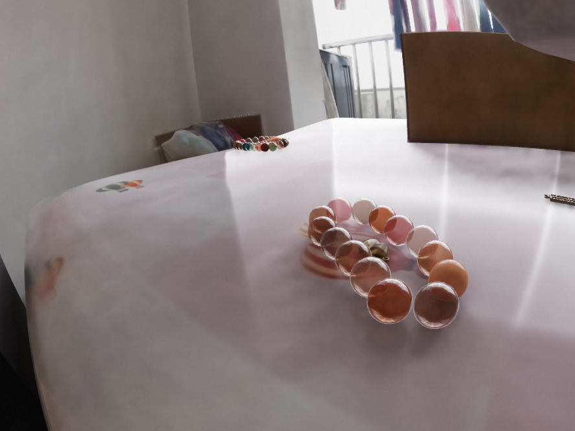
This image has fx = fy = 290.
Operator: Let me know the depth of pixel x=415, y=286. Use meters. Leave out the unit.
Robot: 0.070
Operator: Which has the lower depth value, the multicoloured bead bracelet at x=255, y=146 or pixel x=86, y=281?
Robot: pixel x=86, y=281
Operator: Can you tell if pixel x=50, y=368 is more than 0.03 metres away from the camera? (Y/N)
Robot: Y
